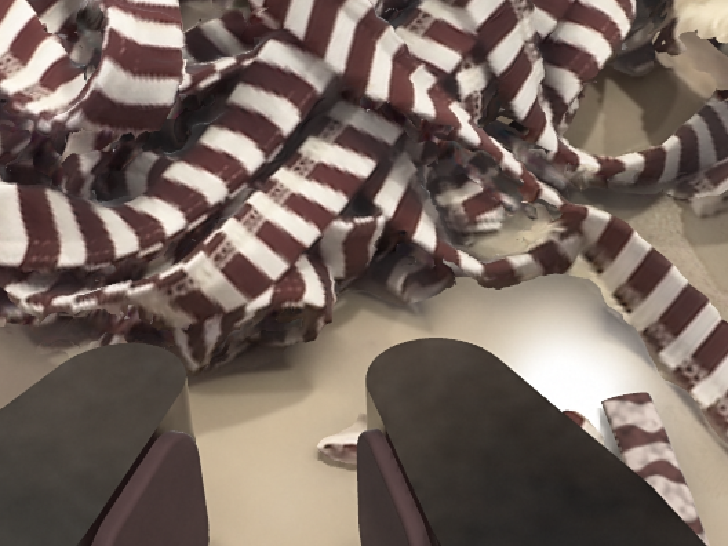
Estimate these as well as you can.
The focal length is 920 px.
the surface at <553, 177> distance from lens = 0.24 m
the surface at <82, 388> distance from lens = 0.13 m
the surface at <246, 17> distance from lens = 0.22 m
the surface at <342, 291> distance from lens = 0.23 m
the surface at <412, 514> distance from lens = 0.11 m
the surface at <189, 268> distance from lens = 0.18 m
